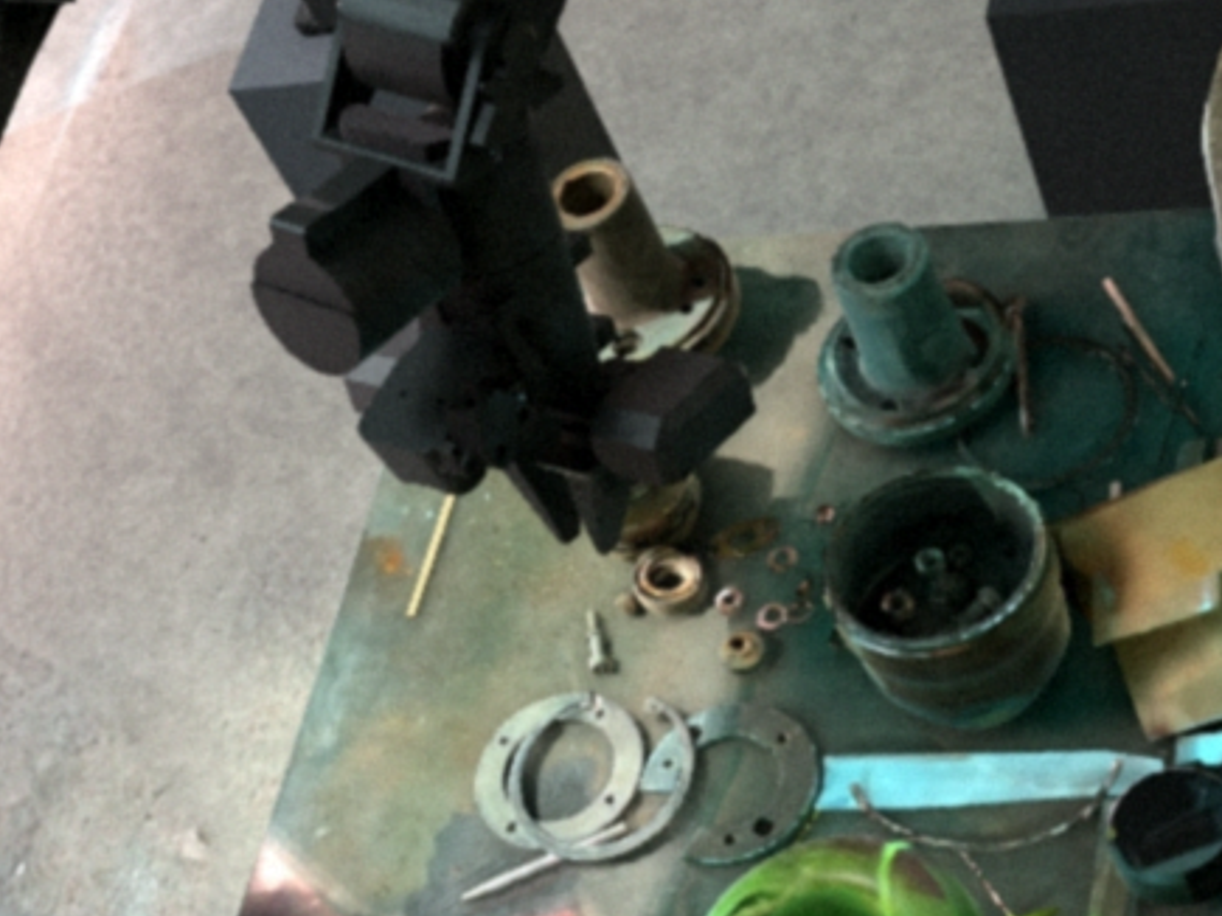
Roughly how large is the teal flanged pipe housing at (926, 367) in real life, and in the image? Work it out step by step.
Real span ≈ 9.2 cm
Opposite edges: (834, 289), (983, 415)
Span in pixels = sqrt((983 - 834)^2 + (415 - 289)^2) = 195 px
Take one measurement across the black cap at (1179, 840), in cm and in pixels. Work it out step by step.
Real span ≈ 5.4 cm
Opposite edges: (1157, 773), (1199, 901)
Span in pixels = sqrt((1199 - 1157)^2 + (901 - 773)^2) = 135 px
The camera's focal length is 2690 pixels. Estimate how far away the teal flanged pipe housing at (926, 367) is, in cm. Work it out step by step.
Depth = focal length * real span / span in pixels = 2690 * 9.2 / 195 = 126.9 cm
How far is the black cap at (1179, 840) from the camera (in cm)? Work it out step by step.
Depth = focal length * real span / span in pixels = 2690 * 5.4 / 135 = 107.6 cm
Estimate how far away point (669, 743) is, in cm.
121.3
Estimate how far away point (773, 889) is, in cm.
103.6
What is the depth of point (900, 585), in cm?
116.4
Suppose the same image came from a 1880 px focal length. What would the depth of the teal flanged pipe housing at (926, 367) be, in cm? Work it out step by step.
Depth = focal length * real span / span in pixels = 1880 * 9.2 / 195 = 88.7 cm
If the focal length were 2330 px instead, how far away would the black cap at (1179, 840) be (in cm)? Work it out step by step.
Depth = focal length * real span / span in pixels = 2330 * 5.4 / 135 = 93.2 cm
